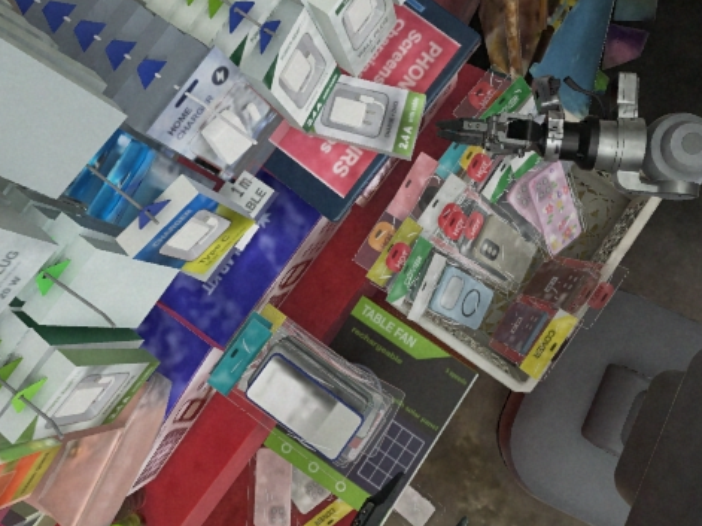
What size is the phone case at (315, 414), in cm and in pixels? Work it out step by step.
Actual span ≈ 23.4 cm
Edges: (229, 350), (363, 451)
Apparent span = sqrt((363 - 229)^2 + (451 - 350)^2) = 168 px
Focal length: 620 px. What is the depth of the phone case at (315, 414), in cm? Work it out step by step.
Distance = focal length * actual span / apparent span = 620 * 23.4 / 168 = 86.4 cm
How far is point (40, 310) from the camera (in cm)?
58.9
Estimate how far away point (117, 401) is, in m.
0.704
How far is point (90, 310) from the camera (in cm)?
64.2
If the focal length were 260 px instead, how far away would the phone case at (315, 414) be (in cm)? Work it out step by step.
Distance = focal length * actual span / apparent span = 260 * 23.4 / 168 = 36.2 cm
